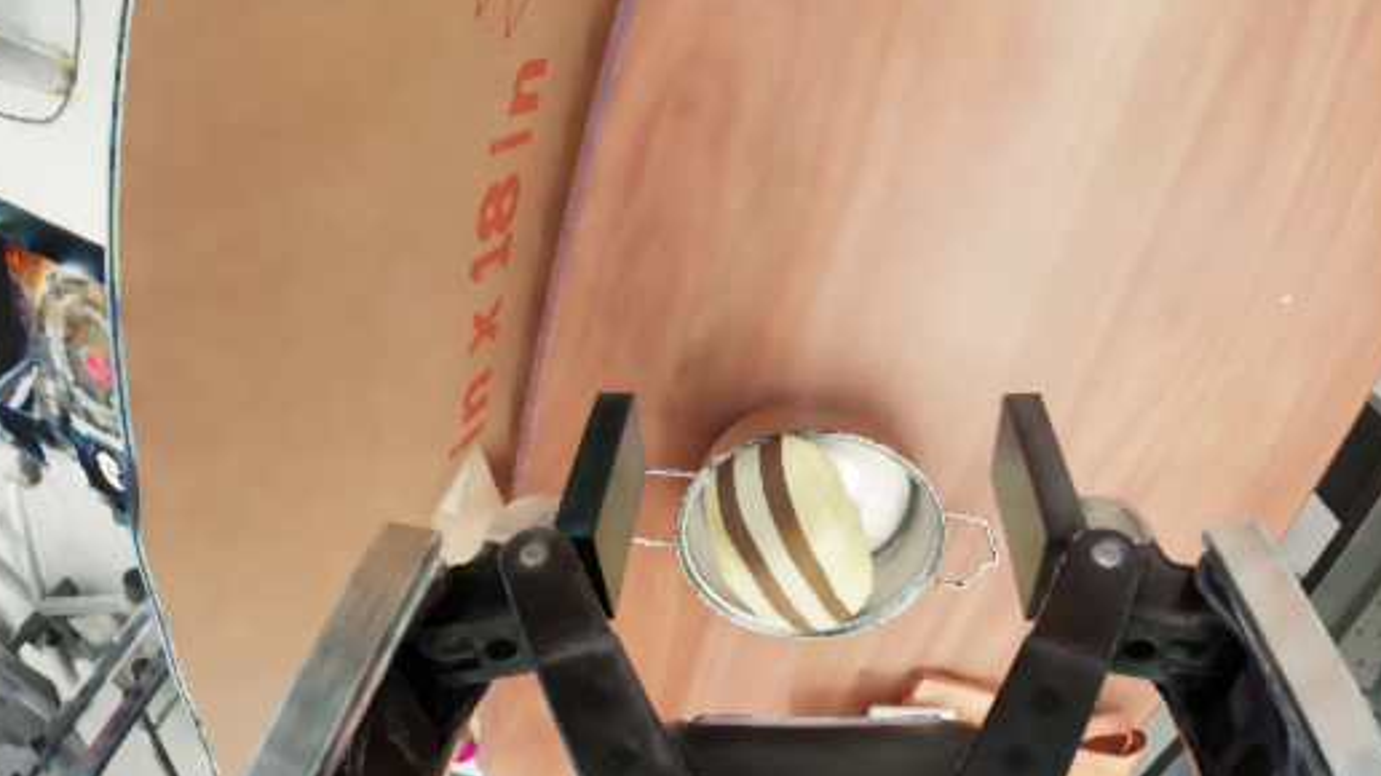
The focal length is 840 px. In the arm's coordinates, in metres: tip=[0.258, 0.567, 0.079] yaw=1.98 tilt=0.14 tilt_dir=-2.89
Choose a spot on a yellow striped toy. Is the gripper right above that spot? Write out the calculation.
Yellow striped toy: pixel (809, 531)
Spot straight below the gripper: (809, 214)
Gap right in the picture ≈ -0.002 m
Gap up in the picture ≈ -0.074 m
Picture right, in the arm's axes = (cos(yaw), sin(yaw)) = (cos(1.98), sin(1.98)) = (-0.398, 0.917)
Picture up, in the arm's axes = (-sin(yaw), cos(yaw)) = (-0.917, -0.398)
Move = gap right * picture right + gap up * picture up = -0.002 * (-0.398, 0.917) + (-0.074) * (-0.917, -0.398) = (0.069, 0.028) m
Target = tip + move = (0.258, 0.567) + (0.069, 0.028) = (0.327, 0.595) m
Distance to move = sqrt(0.069^2 + 0.028^2) = 0.074 m
Lined up (within 0.02 m)? 0.074 >= 0.02, so no
